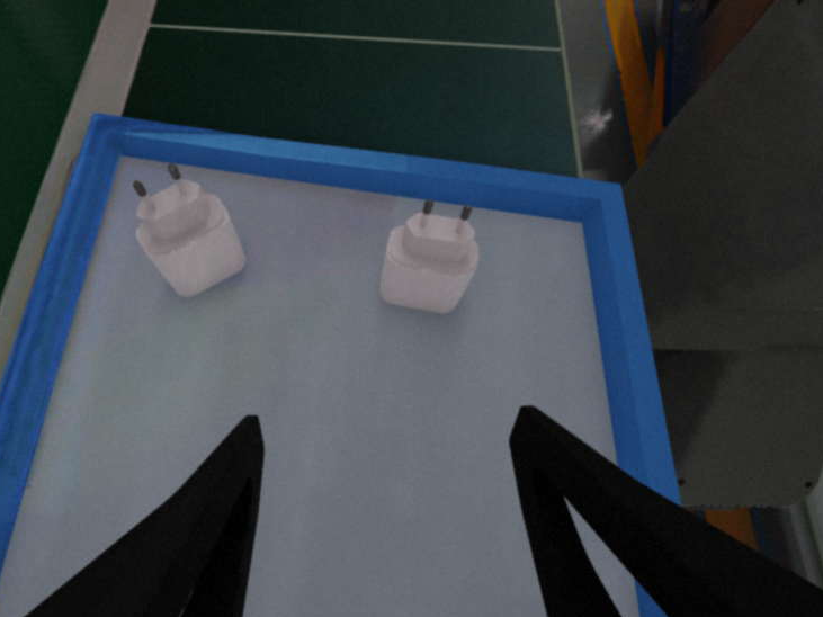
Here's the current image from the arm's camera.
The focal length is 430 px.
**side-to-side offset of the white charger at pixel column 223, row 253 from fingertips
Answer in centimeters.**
Left: 8.4 cm.

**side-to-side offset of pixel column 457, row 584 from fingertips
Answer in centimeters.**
Right: 4.6 cm.

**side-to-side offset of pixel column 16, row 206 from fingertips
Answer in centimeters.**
Left: 24.7 cm.

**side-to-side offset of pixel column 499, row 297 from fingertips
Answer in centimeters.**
Right: 8.5 cm.

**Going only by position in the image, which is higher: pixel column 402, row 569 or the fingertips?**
The fingertips.

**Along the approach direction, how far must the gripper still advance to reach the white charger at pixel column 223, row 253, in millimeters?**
158 mm.

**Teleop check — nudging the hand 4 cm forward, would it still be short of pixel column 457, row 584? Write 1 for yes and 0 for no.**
0

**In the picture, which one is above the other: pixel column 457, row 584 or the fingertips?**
The fingertips.

